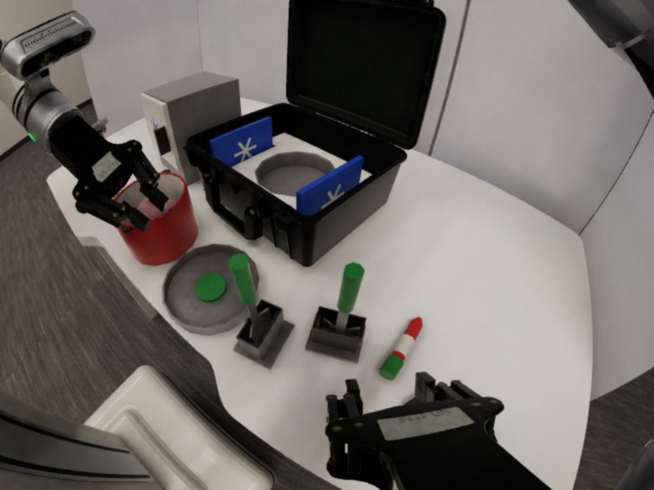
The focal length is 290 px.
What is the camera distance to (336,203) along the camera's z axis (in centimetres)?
30.0

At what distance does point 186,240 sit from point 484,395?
0.426 meters

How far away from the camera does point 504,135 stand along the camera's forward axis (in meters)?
0.479

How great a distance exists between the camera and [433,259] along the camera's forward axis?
0.393 metres

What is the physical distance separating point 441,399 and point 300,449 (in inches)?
6.09

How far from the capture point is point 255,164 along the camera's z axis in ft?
1.461

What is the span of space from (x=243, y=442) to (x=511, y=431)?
861 mm

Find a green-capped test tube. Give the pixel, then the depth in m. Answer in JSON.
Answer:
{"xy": [393, 363], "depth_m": 0.268}

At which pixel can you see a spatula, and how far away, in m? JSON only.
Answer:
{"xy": [352, 274], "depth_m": 0.196}

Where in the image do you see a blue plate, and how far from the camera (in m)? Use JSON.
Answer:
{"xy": [228, 150], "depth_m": 0.419}

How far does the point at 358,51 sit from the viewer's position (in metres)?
0.378

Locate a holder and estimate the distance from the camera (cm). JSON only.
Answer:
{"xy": [273, 341], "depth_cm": 28.7}

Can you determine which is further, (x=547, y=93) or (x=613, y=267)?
(x=547, y=93)

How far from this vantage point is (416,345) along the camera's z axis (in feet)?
0.991

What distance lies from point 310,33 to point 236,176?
313 mm

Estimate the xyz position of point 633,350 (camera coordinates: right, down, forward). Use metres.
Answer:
(0.424, 0.146, 0.209)

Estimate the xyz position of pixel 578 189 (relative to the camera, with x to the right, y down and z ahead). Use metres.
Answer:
(0.542, -0.120, 0.438)

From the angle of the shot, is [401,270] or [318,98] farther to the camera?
[318,98]

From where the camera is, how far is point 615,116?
303 mm

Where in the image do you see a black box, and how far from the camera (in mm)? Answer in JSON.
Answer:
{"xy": [398, 54], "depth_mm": 343}

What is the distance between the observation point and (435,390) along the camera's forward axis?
15.3 centimetres
